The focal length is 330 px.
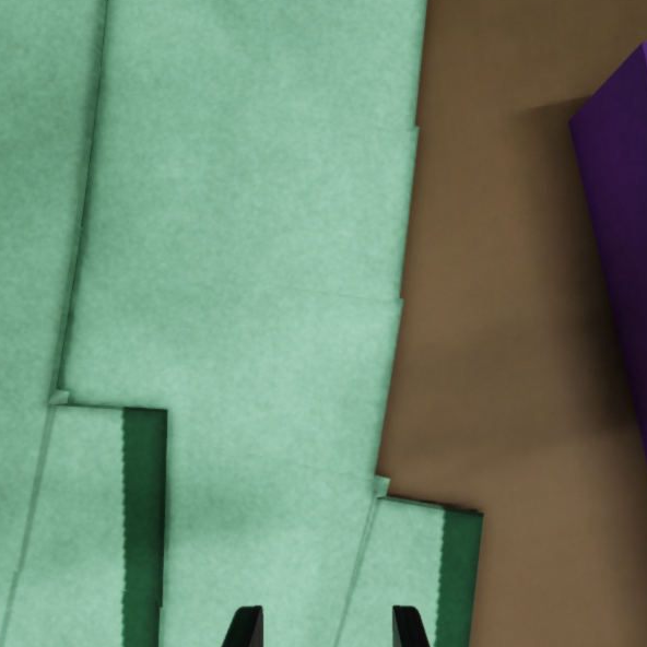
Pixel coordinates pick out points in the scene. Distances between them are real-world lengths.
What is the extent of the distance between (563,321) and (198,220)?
17.8 centimetres

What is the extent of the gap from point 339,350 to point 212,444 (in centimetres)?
7.2

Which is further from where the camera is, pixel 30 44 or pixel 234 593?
pixel 30 44

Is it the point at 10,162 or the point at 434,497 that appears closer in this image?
the point at 434,497

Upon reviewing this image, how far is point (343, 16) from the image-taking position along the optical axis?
0.569 ft

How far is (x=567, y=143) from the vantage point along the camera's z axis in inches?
6.51

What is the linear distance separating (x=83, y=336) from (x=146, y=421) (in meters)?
0.050

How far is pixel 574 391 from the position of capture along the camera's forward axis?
14.9 centimetres

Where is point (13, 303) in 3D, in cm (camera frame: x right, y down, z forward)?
(-13.7, -0.7, 15.7)

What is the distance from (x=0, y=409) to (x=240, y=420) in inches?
4.13

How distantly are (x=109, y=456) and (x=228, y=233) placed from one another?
0.113 m

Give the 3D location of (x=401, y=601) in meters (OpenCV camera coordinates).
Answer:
(0.035, 0.126, 0.134)

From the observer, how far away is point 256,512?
0.143 metres

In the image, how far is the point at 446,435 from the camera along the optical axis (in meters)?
0.149

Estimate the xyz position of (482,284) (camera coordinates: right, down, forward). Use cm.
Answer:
(7.6, -1.7, 15.8)

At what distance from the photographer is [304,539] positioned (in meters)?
0.140

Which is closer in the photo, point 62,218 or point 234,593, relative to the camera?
point 234,593

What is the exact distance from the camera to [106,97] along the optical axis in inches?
6.81

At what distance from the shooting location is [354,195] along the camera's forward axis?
0.529ft

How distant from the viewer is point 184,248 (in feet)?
0.530
